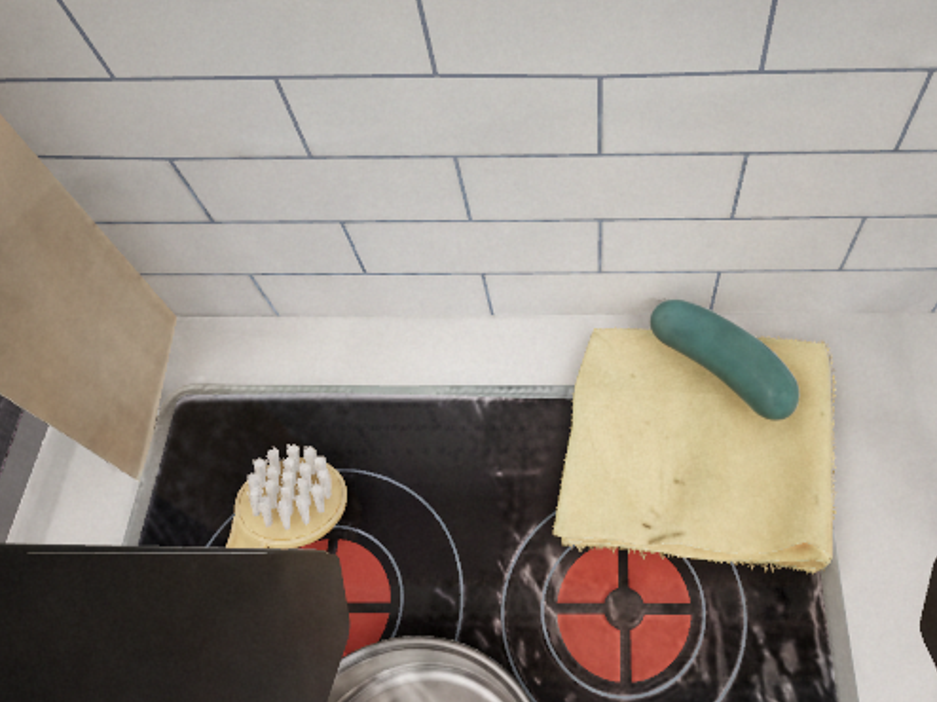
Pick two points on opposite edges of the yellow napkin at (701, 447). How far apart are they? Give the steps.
Actual span ≈ 10.6 cm
Edge pixels: (569, 436), (832, 459)
Span in pixels = sqrt((832 - 569)^2 + (459 - 436)^2) = 264 px
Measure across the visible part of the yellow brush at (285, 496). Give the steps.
Actual span ≈ 4.1 cm
Edge pixels: (237, 496), (346, 496)
Span in pixels = 346 - 237 = 109 px
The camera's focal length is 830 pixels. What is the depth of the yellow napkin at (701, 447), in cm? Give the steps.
Distance = focal length * actual span / span in pixels = 830 * 10.6 / 264 = 33.3 cm
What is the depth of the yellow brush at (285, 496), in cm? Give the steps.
Distance = focal length * actual span / span in pixels = 830 * 4.1 / 109 = 31.2 cm
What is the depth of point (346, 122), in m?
0.270
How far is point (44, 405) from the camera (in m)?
0.285
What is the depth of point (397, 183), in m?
0.297
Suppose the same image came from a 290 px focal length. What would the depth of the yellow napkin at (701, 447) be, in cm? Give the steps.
Distance = focal length * actual span / span in pixels = 290 * 10.6 / 264 = 11.6 cm
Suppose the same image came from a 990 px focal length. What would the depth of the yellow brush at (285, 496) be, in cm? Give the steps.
Distance = focal length * actual span / span in pixels = 990 * 4.1 / 109 = 37.2 cm
